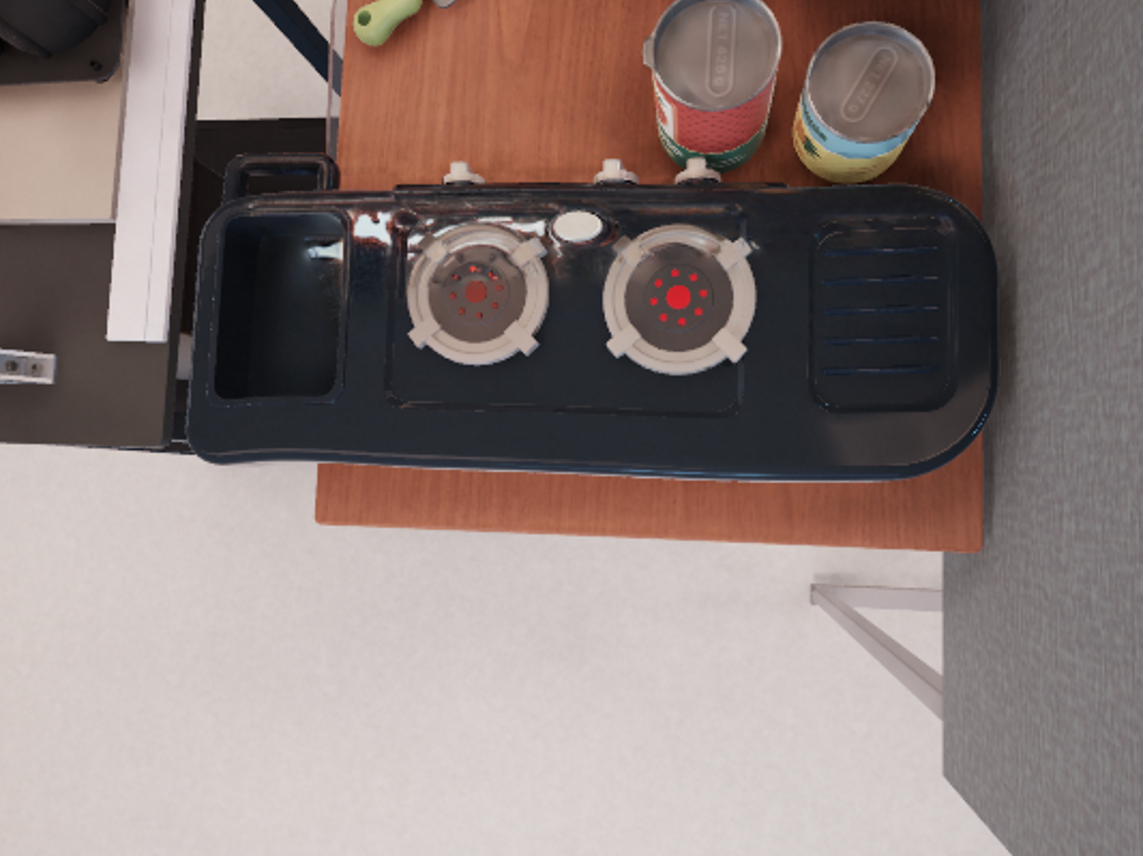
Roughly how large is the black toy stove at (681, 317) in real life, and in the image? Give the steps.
Real size ~ 44.4 cm
Edge pixels: (195, 303), (999, 327)
Size in pixels = sqrt((999 - 195)**2 + (327 - 303)**2) = 804 px
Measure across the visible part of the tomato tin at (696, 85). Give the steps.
Real size ~ 6.0 cm
Edge pixels: (654, 85), (774, 85)
Size in pixels = 774 - 654 = 120 px
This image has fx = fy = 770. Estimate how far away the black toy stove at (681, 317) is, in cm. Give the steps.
Depth = focal length * real size / size in pixels = 770 * 44.4 / 804 = 42.5 cm
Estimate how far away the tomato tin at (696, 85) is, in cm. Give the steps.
Depth = focal length * real size / size in pixels = 770 * 6.0 / 120 = 38.5 cm
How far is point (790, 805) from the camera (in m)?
1.11
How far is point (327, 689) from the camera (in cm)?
120.6
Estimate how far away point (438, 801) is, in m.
1.17
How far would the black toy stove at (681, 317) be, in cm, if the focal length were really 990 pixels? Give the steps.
Depth = focal length * real size / size in pixels = 990 * 44.4 / 804 = 54.7 cm
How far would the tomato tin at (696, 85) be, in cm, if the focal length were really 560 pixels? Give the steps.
Depth = focal length * real size / size in pixels = 560 * 6.0 / 120 = 28.0 cm
